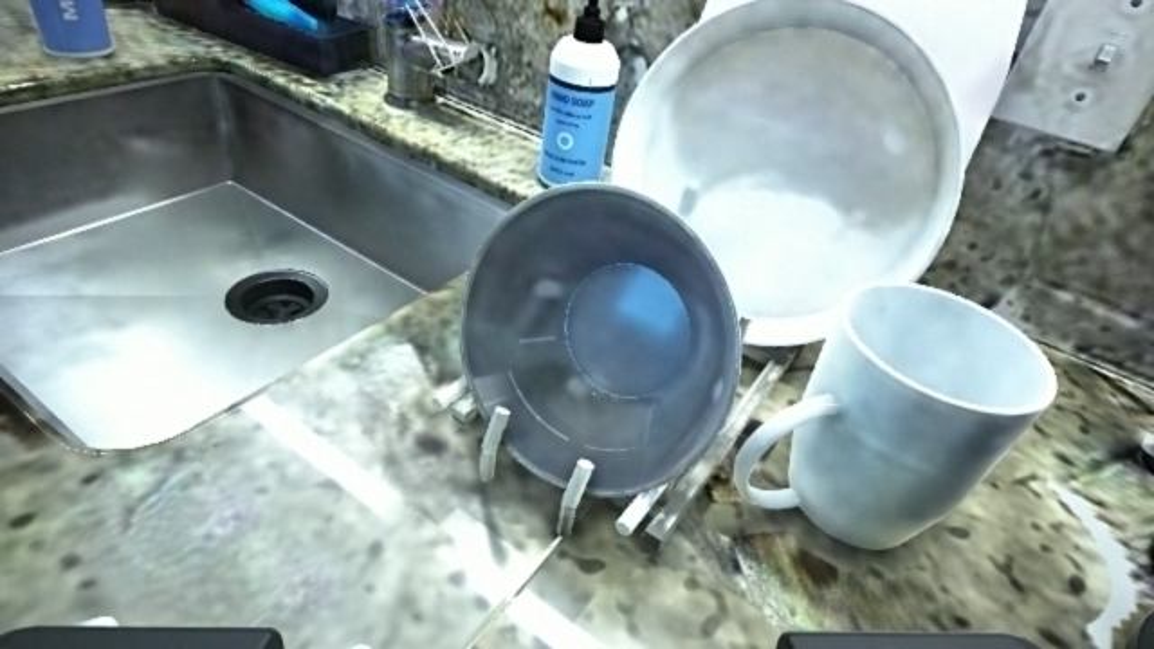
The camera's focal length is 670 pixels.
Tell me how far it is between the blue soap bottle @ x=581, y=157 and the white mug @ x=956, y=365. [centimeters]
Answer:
About 35.8 cm.
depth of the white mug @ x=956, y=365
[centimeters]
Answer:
About 34.2 cm.
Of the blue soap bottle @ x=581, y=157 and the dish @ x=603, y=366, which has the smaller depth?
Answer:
The dish.
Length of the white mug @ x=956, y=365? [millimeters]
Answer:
About 136 mm.
